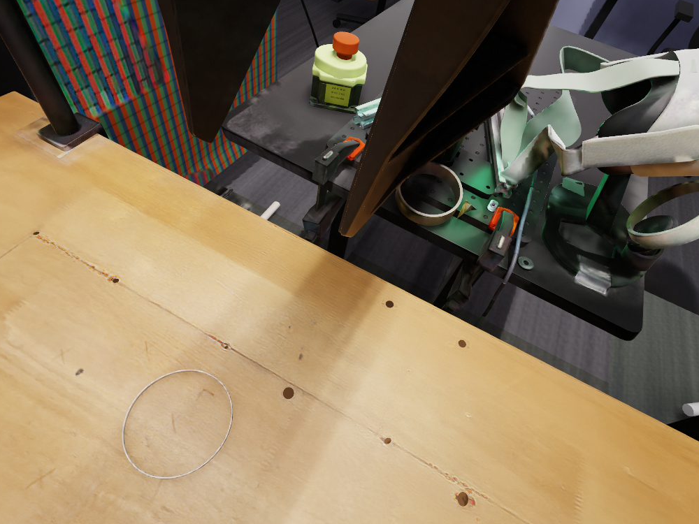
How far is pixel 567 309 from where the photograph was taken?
1.462 ft

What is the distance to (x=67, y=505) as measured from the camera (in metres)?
0.247

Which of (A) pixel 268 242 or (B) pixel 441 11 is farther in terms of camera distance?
(A) pixel 268 242

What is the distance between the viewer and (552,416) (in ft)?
1.096

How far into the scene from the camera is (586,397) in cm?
35.0

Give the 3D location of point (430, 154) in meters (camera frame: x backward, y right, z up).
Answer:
(-0.131, 0.029, 0.038)

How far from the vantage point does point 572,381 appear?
1.173 ft

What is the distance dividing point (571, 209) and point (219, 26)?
0.536 metres

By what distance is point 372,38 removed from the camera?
2.519ft

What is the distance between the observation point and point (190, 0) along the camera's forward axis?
0.117 meters

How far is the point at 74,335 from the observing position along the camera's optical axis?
31.2cm

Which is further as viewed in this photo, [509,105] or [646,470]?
[509,105]

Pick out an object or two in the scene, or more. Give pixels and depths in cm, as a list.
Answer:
- tape roll (444, 170): 48.2 cm
- container (341, 76): 55.3 cm
- clamp (325, 210): 52.1 cm
- white vr headset (650, 125): 34.9 cm

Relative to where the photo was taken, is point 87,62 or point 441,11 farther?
point 87,62

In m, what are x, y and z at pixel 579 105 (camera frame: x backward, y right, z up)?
(-0.733, 0.458, 0.313)

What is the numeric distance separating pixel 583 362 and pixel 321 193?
1.342 meters

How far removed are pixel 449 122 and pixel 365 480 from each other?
0.266 m

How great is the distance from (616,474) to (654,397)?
1.374 metres
